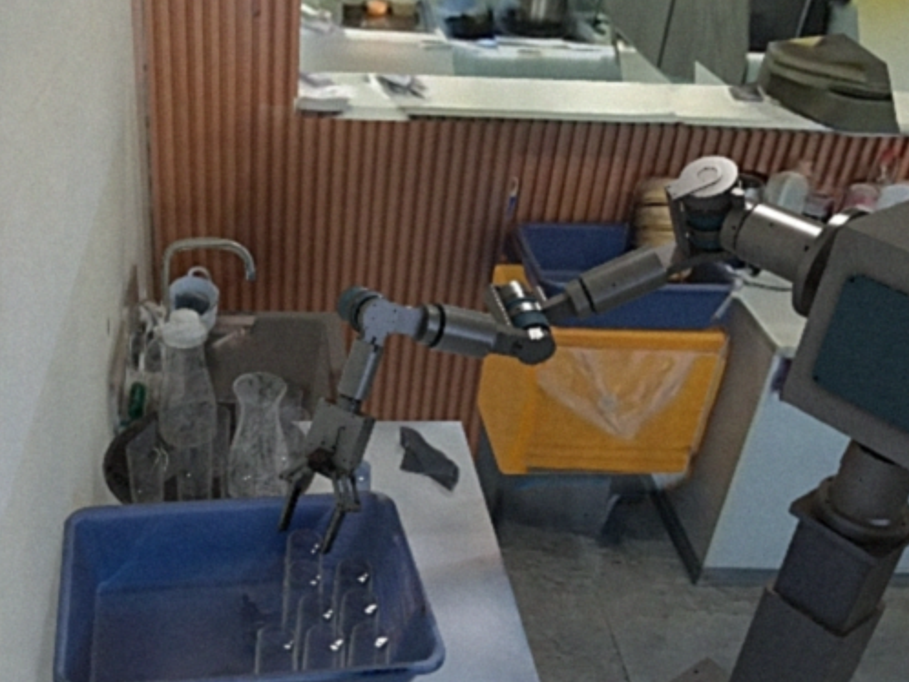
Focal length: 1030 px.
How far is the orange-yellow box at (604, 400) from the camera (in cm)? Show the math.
True size ≈ 63.2 cm
Opposite edges: (480, 409), (707, 393)
Size in the image = √((707 − 480)² + (409 − 393)²) = 228 px
Distance from the camera = focal length × true size ÷ size in the image = 1030 × 63.2 ÷ 228 = 285.5 cm
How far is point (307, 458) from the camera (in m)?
1.506
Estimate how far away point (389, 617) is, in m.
1.538
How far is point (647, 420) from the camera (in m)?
2.788
